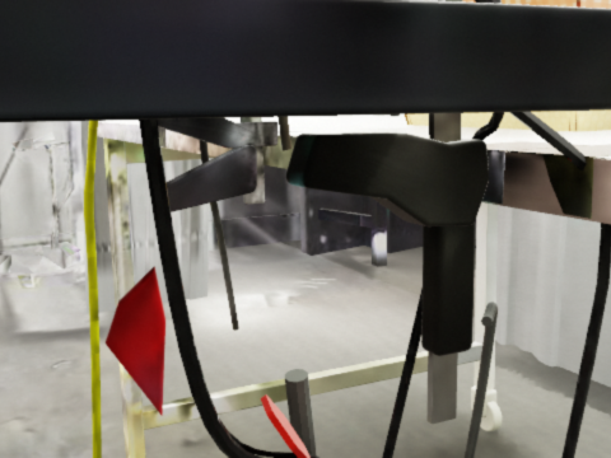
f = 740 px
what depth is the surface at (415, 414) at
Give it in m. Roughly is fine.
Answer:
Its depth is about 1.9 m.
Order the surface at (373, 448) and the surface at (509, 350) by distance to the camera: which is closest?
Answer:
Should be the surface at (373, 448).
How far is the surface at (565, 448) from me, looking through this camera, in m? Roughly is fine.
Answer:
About 0.3 m.
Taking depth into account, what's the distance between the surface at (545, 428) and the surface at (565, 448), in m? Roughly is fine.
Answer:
Looks like 1.6 m.
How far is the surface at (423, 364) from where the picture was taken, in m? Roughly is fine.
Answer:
It's 1.7 m away.
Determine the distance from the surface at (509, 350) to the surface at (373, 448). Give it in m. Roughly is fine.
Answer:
I get 0.8 m.
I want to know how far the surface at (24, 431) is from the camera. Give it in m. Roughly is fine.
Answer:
Around 1.8 m.
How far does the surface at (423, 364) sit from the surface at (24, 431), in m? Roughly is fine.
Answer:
That's roughly 1.0 m.
